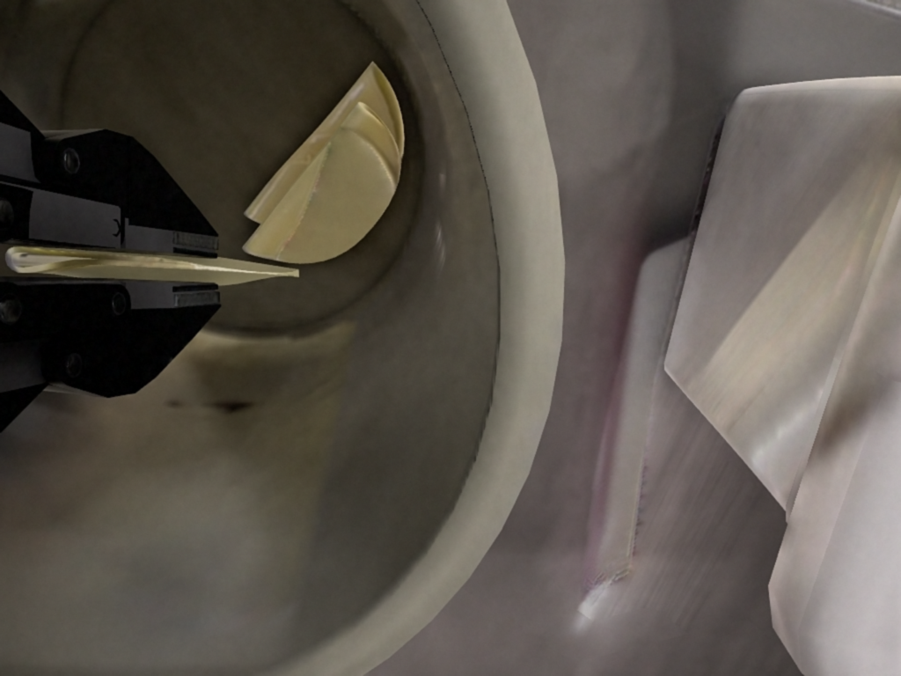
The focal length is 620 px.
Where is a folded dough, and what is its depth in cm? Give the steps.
Location: (340, 204)
Edge pixels: (286, 262), (390, 132)
Apparent size = sqrt((390 - 286)**2 + (262 - 132)**2) = 166 px
True size ~ 7.8 cm
Distance = focal length * true size / apparent size = 620 * 7.8 / 166 = 29.1 cm
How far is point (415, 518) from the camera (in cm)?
13.4
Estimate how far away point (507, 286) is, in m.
0.097
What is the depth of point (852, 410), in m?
0.145
